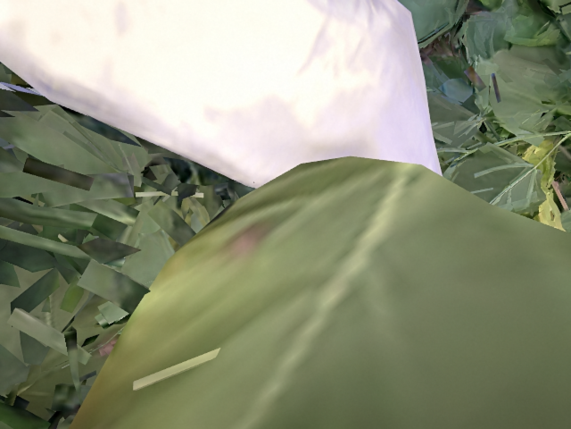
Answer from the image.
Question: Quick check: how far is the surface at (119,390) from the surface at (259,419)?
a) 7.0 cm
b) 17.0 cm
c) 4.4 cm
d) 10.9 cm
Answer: c

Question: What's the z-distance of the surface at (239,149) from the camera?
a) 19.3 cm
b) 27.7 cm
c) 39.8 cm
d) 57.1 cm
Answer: a

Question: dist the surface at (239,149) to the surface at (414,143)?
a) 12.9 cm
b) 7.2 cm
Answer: a

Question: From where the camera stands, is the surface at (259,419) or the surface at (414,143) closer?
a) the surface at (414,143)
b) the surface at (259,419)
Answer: b

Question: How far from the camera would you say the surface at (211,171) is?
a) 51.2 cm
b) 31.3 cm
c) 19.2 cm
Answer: c

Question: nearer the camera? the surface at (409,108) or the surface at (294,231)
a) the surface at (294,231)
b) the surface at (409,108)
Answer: a

